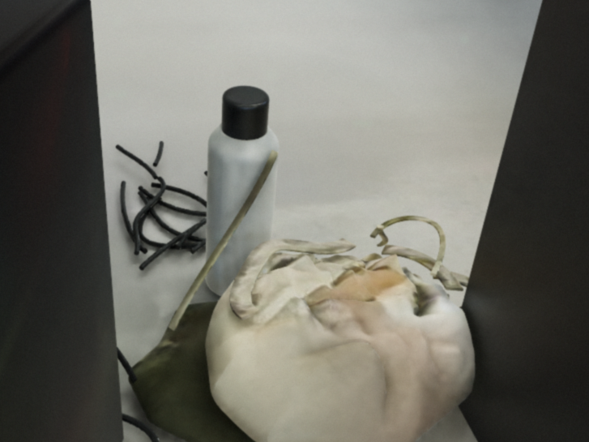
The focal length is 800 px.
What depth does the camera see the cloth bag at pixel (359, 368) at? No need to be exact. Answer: It's 27 inches away.
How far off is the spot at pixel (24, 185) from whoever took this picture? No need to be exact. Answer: It's roughly 18 inches from the lens.
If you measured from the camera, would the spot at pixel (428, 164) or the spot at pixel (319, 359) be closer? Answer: The spot at pixel (319, 359) sits closer.
